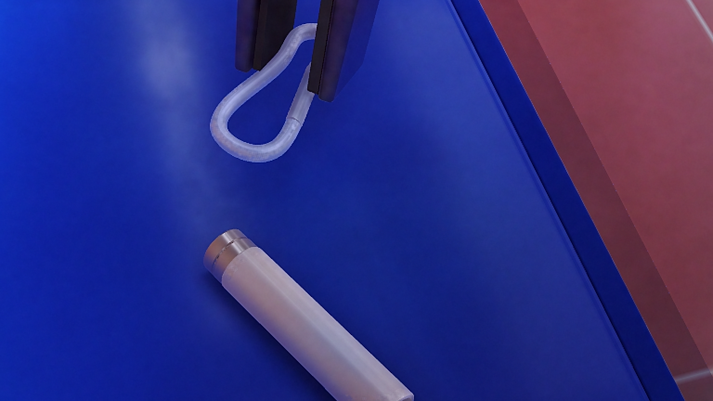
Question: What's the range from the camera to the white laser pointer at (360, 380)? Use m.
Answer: 0.248 meters

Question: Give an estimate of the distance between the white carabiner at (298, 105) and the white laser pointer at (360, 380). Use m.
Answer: 0.071 meters

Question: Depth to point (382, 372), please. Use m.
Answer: 0.250 meters

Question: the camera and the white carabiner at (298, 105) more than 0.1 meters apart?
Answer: yes

